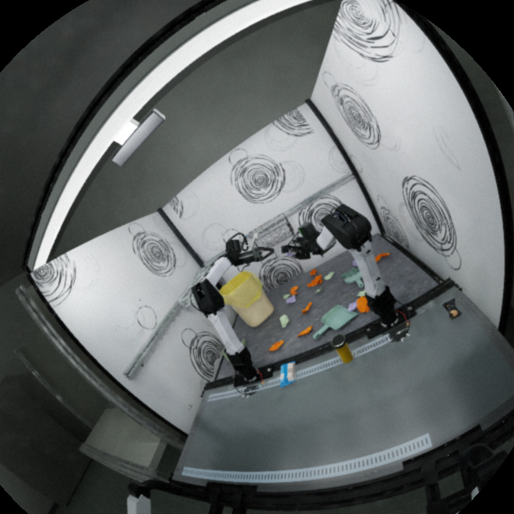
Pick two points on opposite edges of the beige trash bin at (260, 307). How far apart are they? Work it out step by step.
Physical size: about 18.5 cm
Opposite edges: (241, 317), (268, 299)
Size in pixels = sqrt((268 - 241)^2 + (317 - 299)^2) = 32 px
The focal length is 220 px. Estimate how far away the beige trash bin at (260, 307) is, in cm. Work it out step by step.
Depth = focal length * physical size / size in pixels = 220 * 18.5 / 32 = 127.2 cm
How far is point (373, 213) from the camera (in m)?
1.183
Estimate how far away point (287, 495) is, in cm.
37.4
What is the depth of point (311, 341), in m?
0.873
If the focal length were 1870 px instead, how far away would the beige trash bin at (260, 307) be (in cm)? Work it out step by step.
Depth = focal length * physical size / size in pixels = 1870 * 18.5 / 32 = 1081.1 cm
